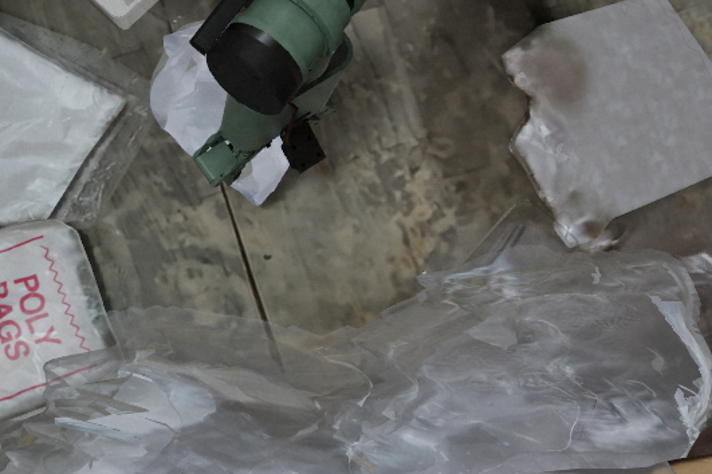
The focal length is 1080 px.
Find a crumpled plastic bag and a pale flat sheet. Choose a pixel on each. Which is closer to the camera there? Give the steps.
Crumpled plastic bag: pixel (439, 447), depth ~ 86.4 cm
Pale flat sheet: pixel (655, 129), depth ~ 108.4 cm
Comparison: 86.4 < 108.4
Closer to the camera: crumpled plastic bag
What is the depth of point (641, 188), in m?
1.075
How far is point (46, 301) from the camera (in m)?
0.977
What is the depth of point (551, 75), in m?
1.079
